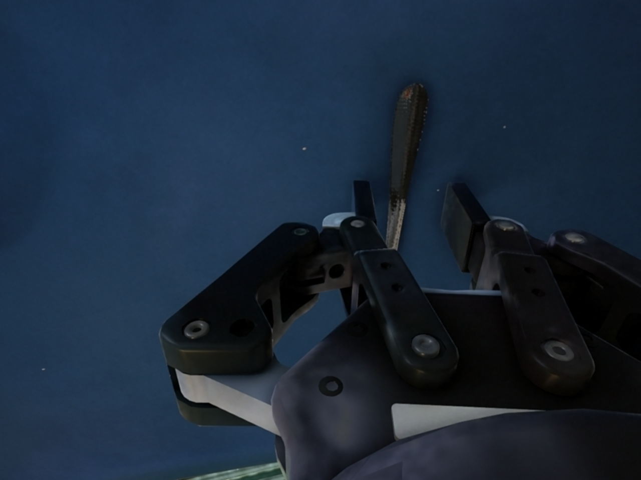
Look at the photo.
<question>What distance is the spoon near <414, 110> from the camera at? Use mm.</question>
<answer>155</answer>
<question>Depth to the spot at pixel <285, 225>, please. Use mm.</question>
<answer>123</answer>
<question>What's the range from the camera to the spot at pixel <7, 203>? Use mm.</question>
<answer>188</answer>
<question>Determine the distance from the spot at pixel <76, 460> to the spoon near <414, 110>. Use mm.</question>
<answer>352</answer>
